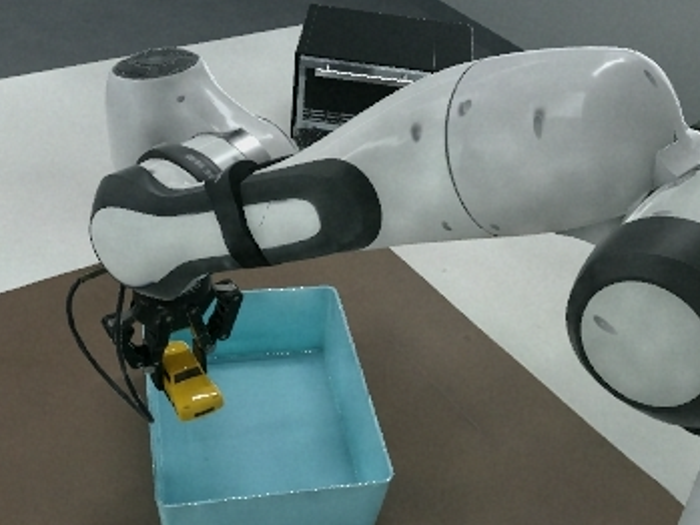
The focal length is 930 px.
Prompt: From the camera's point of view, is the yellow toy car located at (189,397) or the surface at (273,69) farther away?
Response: surface at (273,69)

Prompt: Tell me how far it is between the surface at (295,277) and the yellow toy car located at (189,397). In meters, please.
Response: 0.46

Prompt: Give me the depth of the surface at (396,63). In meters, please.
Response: 1.54

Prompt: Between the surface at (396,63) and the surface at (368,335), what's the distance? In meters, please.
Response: 0.50

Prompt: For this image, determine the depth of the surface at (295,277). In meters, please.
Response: 1.36

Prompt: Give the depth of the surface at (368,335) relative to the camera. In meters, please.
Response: 1.28

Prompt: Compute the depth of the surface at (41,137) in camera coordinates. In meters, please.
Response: 1.61

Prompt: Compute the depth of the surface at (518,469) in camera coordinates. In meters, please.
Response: 1.11

